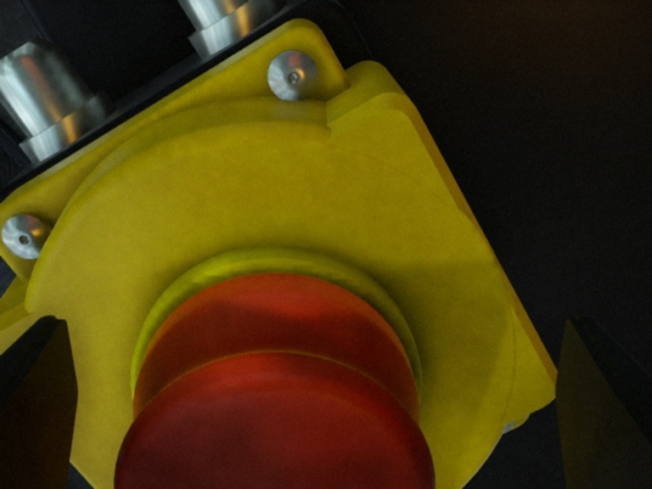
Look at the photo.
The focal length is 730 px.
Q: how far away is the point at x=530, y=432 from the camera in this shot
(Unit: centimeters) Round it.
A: Maybe 19 cm.
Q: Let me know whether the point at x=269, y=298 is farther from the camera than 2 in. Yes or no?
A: yes
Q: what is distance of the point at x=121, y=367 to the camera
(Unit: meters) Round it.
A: I'd say 0.11 m.
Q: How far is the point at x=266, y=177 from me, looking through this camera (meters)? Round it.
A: It's 0.10 m away.
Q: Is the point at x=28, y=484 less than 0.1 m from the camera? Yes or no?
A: yes
